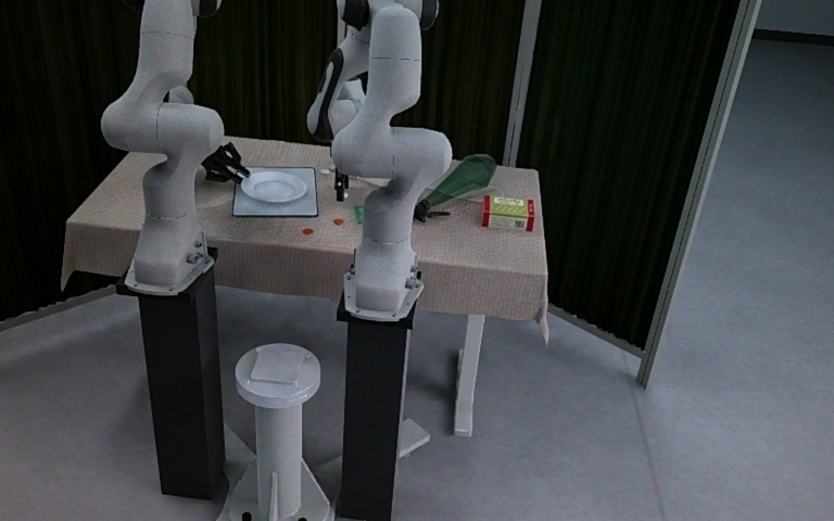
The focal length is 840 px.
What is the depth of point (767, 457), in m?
2.63
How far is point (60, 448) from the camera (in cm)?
243.8
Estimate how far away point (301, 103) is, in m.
2.79
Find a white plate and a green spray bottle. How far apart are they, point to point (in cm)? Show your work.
White plate: pixel (275, 190), depth ≈ 234.5 cm
Green spray bottle: pixel (467, 178), depth ≈ 237.0 cm
Difference in the image plane ≈ 54.1 cm
Depth difference = 237.0 − 234.5 = 2.5 cm
Total distance = √(difference in the image plane² + depth difference²) = √(54.1² + 2.5²) = 54.2 cm
